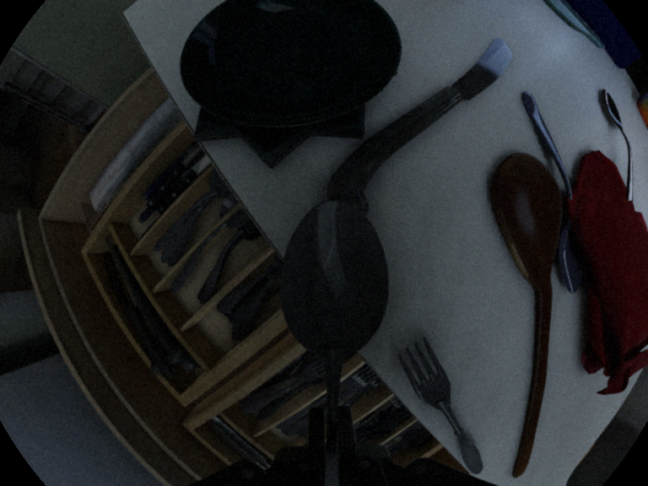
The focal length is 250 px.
[INFO] fingertip plane to the dark green dish seen at (280, 87) (cm): 2.0
[INFO] forward reach from the gripper tips to the small spoon seen at (571, 272) (cm): 2.3
[INFO] end effector approach distance the metal fork seen at (428, 393) (cm): 2.6
